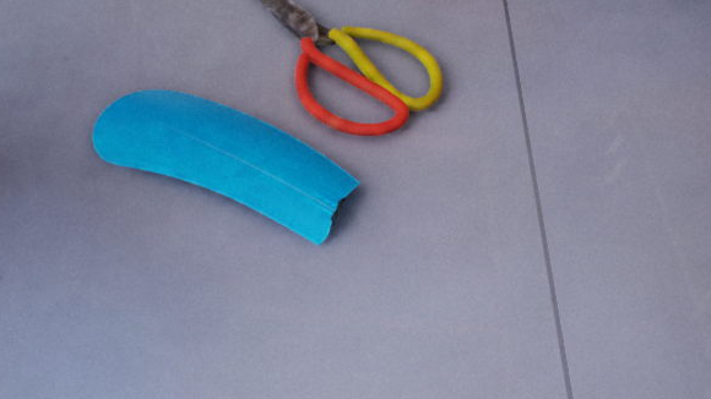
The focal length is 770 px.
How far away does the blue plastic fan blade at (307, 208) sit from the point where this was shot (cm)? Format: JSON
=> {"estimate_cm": 45.9}
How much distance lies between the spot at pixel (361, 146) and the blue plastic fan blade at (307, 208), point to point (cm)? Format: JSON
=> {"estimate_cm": 7.0}
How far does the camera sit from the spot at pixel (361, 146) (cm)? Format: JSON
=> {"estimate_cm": 50.7}
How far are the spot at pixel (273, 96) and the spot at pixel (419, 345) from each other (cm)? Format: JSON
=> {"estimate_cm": 20.4}
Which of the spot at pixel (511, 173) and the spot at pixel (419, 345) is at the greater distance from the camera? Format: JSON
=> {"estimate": "spot at pixel (511, 173)"}
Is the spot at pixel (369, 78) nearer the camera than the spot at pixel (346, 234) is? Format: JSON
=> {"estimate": false}
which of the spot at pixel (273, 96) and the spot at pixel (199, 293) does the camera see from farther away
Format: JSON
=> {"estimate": "spot at pixel (273, 96)"}
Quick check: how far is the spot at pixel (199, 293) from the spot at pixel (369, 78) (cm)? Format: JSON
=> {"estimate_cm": 20.2}
